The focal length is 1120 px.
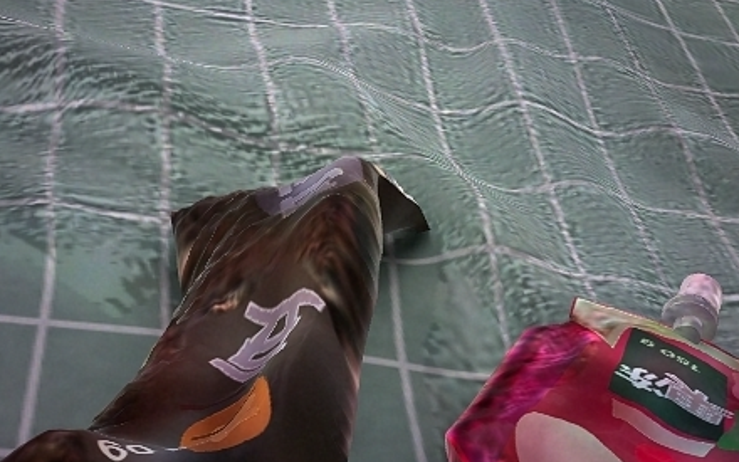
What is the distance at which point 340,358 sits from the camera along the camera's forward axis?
281 millimetres

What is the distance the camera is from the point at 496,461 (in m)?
0.308

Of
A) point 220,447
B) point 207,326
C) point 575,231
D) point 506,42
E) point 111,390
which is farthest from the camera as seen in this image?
point 506,42

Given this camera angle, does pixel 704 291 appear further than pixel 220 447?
Yes

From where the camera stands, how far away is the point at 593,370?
1.135ft

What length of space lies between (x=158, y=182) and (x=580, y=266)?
0.508 ft

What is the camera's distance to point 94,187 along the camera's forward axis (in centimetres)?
37.5

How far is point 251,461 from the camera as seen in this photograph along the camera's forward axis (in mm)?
249

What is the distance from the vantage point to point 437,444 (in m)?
0.339

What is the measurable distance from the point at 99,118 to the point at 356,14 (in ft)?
0.495

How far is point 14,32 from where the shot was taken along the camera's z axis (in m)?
0.406

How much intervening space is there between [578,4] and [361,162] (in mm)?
247

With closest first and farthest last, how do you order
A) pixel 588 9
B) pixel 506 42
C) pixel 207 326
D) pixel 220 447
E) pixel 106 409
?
pixel 220 447 < pixel 106 409 < pixel 207 326 < pixel 506 42 < pixel 588 9

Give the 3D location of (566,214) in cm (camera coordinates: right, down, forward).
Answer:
(7.6, -0.6, 43.3)

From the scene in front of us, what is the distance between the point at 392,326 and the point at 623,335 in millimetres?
75

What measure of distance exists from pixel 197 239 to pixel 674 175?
8.98 inches

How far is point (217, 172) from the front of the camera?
0.397m

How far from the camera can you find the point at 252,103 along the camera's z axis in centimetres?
41.9

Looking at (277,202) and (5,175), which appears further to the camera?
(5,175)

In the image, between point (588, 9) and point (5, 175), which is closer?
point (5, 175)

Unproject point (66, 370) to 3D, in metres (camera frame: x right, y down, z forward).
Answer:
(-0.086, 0.040, 0.321)

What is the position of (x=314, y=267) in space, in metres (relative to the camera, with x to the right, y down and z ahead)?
(-0.014, 0.010, 0.290)

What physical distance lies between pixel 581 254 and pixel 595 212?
0.080 feet
